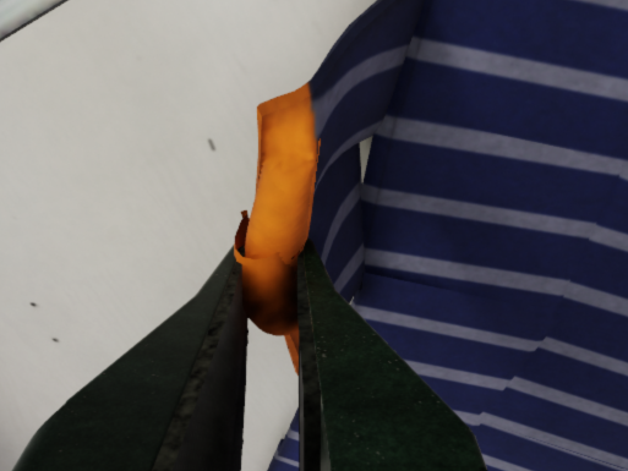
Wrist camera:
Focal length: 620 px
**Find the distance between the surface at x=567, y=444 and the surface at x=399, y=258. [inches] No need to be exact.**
5

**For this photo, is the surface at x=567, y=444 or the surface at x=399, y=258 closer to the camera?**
surface at x=399, y=258

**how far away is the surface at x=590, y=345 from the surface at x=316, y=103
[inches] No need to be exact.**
7

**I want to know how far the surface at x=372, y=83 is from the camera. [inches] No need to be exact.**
7

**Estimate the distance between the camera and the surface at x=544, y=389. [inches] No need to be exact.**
10

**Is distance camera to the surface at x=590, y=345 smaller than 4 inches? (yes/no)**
no

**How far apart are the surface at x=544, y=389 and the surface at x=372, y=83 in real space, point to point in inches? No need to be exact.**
6

